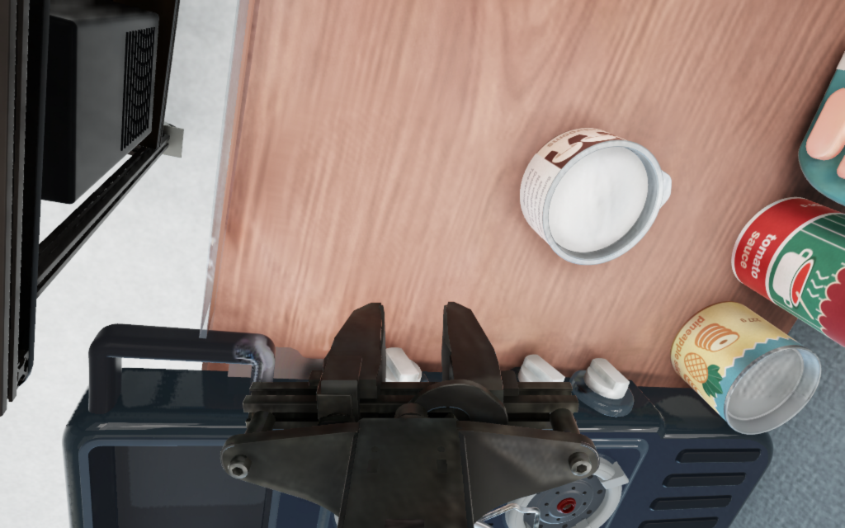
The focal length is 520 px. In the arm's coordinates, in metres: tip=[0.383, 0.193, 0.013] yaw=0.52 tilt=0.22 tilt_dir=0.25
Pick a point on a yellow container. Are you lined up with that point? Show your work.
Yellow container: at (724, 354)
Where the gripper would land: (380, 237)
Offset right in the picture ≈ 0.207 m
Offset up in the picture ≈ -0.083 m
Picture right, in the arm's axes = (cos(yaw), sin(yaw)) = (cos(0.52), sin(0.52)) = (0.868, 0.497)
Picture up, in the arm's axes = (-sin(yaw), cos(yaw)) = (-0.497, 0.868)
Move = offset right × picture right + offset up × picture up = 0.207 × (0.868, 0.497) + (-0.083) × (-0.497, 0.868) = (0.221, 0.031) m
Goal = tip + move = (0.383, 0.193) + (0.221, 0.031) = (0.604, 0.224) m
Length of the move = √(0.221² + 0.031²) = 0.223 m
Lined up (within 0.02 m)? 0.223 ≥ 0.02, so no
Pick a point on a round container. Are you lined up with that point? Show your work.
Round container: at (596, 176)
Where the gripper would land: (380, 237)
Offset right in the picture ≈ 0.108 m
Offset up in the picture ≈ 0.034 m
Picture right, in the arm's axes = (cos(yaw), sin(yaw)) = (cos(0.52), sin(0.52)) = (0.868, 0.497)
Picture up, in the arm's axes = (-sin(yaw), cos(yaw)) = (-0.497, 0.868)
Move = offset right × picture right + offset up × picture up = 0.108 × (0.868, 0.497) + 0.034 × (-0.497, 0.868) = (0.077, 0.083) m
Goal = tip + move = (0.383, 0.193) + (0.077, 0.083) = (0.460, 0.276) m
Length of the move = √(0.077² + 0.083²) = 0.113 m
Lined up (within 0.02 m)? 0.113 ≥ 0.02, so no
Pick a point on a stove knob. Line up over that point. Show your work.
Stove knob: at (608, 378)
Where the gripper would land: (380, 237)
Offset right in the picture ≈ 0.139 m
Offset up in the picture ≈ -0.101 m
Picture right, in the arm's axes = (cos(yaw), sin(yaw)) = (cos(0.52), sin(0.52)) = (0.868, 0.497)
Picture up, in the arm's axes = (-sin(yaw), cos(yaw)) = (-0.497, 0.868)
Move = offset right × picture right + offset up × picture up = 0.139 × (0.868, 0.497) + (-0.101) × (-0.497, 0.868) = (0.171, -0.019) m
Goal = tip + move = (0.383, 0.193) + (0.171, -0.019) = (0.554, 0.174) m
Length of the move = √(0.171² + (-0.019)²) = 0.172 m
Lined up to begin with (within 0.02 m)? 0.172 ≥ 0.02, so no
